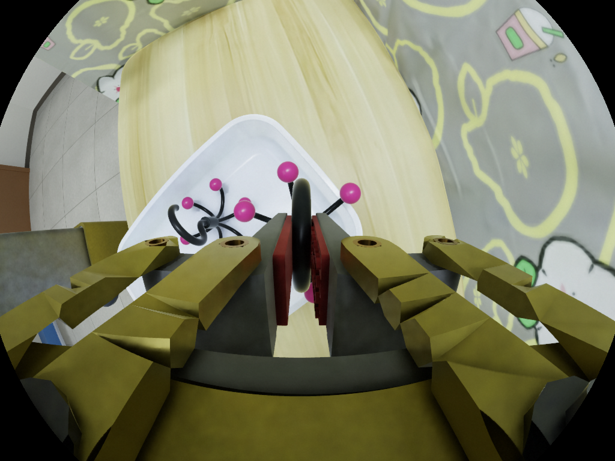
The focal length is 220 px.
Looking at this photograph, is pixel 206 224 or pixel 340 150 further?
pixel 340 150

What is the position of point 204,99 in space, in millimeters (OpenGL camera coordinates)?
(-190, 241, -334)

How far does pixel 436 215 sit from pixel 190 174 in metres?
0.396

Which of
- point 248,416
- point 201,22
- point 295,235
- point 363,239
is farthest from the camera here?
point 201,22

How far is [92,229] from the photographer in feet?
1.003

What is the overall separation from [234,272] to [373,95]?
0.402 m

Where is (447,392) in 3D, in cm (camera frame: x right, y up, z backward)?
(1.1, -1.3, -1.2)

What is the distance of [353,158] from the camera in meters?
0.336

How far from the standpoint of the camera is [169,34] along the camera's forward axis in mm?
324

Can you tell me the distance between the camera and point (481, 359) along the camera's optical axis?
0.043 feet

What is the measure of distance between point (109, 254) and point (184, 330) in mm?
520

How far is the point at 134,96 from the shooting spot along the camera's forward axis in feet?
1.100

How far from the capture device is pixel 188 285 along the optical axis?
25 mm

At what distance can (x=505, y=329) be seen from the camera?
15 mm

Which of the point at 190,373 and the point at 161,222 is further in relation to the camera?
the point at 161,222

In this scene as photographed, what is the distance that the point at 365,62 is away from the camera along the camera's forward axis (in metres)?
0.324

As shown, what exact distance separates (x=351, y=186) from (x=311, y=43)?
0.350 metres
